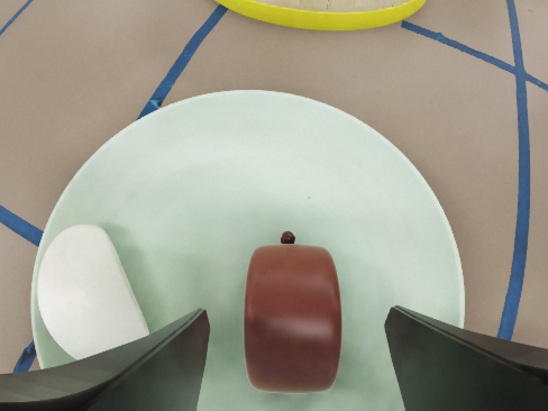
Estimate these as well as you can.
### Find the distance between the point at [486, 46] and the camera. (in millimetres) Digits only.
229

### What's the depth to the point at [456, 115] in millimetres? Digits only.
203

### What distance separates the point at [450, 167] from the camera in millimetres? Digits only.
189

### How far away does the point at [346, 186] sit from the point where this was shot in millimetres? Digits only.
175

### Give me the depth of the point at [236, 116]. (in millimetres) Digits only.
180

